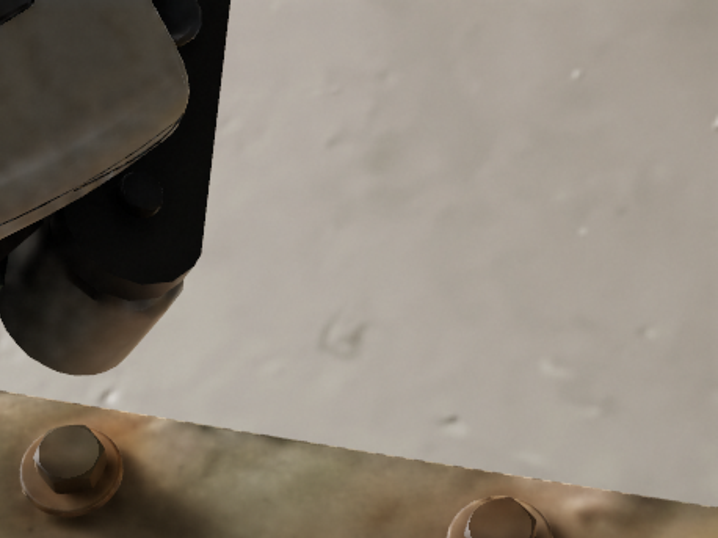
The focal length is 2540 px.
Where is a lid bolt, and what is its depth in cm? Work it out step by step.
Position in the image: (80, 449)
Endpoints: (47, 431), (93, 486)
Size in pixels = √((93 - 47)² + (486 - 431)²) = 72 px
Real size ≈ 1.7 cm
Depth = focal length · real size / size in pixels = 2540 · 1.7 / 72 = 60.0 cm
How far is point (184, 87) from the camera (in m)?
0.427
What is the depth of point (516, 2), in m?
1.999
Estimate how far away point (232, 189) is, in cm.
193.0
